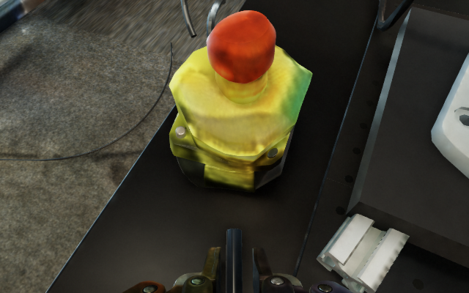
1. Tell me which way, left or right, the TCP should go for the spot at pixel (x=72, y=275).
Confirmed: left.
2. Checking: how far is the spot at pixel (x=186, y=247) from my camera right now, in inches? Roughly is fine.
It's about 8 in away.
3. How far do the fingertips need to slide left or right to match up with the spot at pixel (x=146, y=247), in inches? Roughly is fine.
2 in to the left to line up with the spot at pixel (x=146, y=247).
4. what's the forward distance to the spot at pixel (x=146, y=247) from the fingertips along the approach axis
Report lengths in inches. Roughly is fine.
About 1 in, forward only.
5. Say whether the arm needs to shift left or right to align with the spot at pixel (x=186, y=247).
The spot at pixel (x=186, y=247)? left.
